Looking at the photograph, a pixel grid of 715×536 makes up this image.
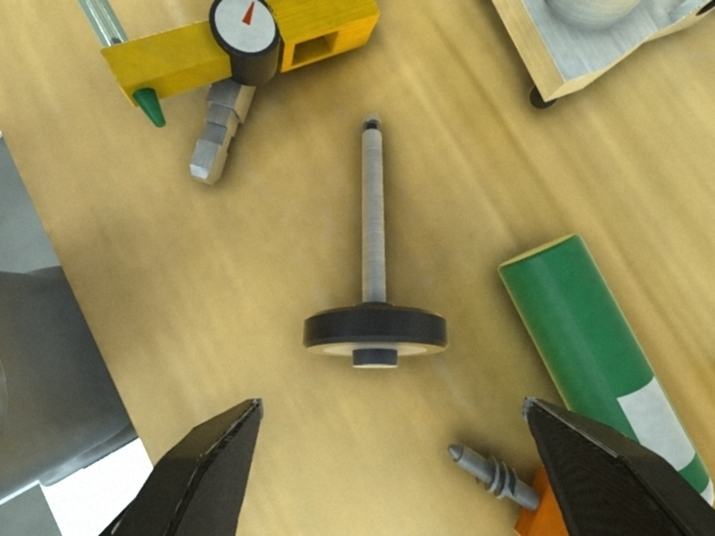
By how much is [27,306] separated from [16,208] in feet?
3.597

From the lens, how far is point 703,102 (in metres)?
0.151

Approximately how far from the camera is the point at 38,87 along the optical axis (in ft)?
0.485

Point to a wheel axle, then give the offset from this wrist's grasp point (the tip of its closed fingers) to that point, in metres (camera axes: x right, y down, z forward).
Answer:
(415,331), offset (0.007, -0.018, 0.004)

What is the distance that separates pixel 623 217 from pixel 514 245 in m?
0.049

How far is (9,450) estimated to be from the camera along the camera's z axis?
0.359 feet

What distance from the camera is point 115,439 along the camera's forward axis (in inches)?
6.38

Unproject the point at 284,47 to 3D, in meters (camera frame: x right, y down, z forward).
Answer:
(-0.027, -0.082, 0.125)

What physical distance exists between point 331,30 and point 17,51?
5.63 inches

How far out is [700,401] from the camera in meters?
0.136

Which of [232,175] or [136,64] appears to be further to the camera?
[232,175]

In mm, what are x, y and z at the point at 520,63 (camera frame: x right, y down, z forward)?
(74, -92, 152)

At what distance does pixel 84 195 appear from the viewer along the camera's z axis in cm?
14.3

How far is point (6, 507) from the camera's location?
0.817 meters

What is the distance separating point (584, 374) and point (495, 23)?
0.154 m

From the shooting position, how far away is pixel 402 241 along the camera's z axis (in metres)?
0.142
